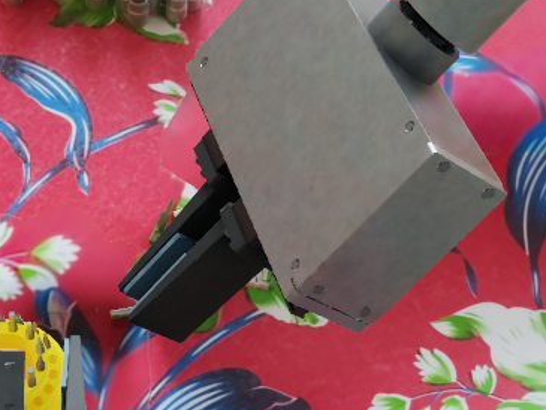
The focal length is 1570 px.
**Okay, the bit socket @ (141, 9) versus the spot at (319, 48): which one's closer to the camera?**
the spot at (319, 48)

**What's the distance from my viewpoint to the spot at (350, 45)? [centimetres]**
62.2 cm

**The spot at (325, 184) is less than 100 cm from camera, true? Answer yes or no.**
yes

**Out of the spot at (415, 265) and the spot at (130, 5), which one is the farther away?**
the spot at (130, 5)

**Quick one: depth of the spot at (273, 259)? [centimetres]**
60.8 cm

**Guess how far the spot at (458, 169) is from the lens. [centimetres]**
57.5 cm

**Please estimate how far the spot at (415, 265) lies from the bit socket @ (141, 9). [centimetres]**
26.1 cm

